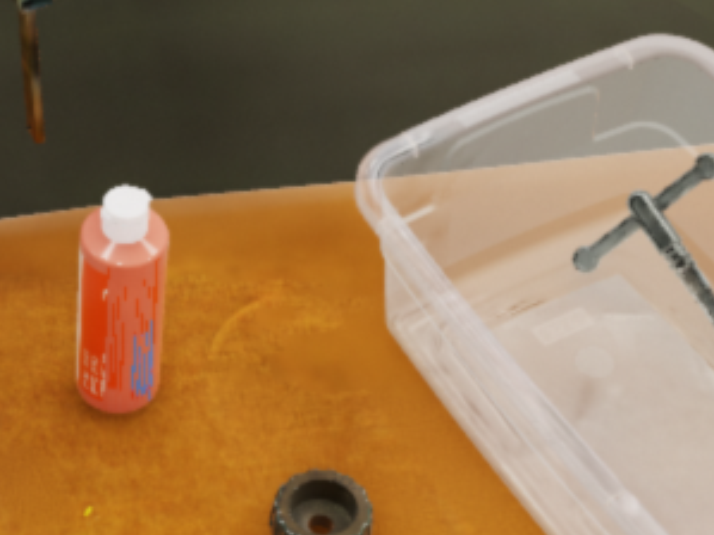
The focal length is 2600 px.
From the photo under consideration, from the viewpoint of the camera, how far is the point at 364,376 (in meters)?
1.62

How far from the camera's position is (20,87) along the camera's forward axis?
2430mm

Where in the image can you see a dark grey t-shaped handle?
(645, 206)

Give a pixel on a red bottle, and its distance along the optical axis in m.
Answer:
(113, 333), 1.516 m

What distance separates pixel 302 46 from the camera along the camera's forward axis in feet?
8.24

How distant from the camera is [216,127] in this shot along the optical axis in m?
2.42

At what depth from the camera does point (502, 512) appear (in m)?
1.56

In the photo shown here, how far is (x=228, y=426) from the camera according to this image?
1580 mm

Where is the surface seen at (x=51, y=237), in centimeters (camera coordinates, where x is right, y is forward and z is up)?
(-20.0, 169.4, 2.0)

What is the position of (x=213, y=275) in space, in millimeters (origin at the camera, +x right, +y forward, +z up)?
(-92, 1664, -5)

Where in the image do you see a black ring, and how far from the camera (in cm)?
[311,507], 152.9 cm

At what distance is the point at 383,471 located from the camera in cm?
156.8

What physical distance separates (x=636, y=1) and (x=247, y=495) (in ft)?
3.89

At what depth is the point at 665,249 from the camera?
165.7 cm
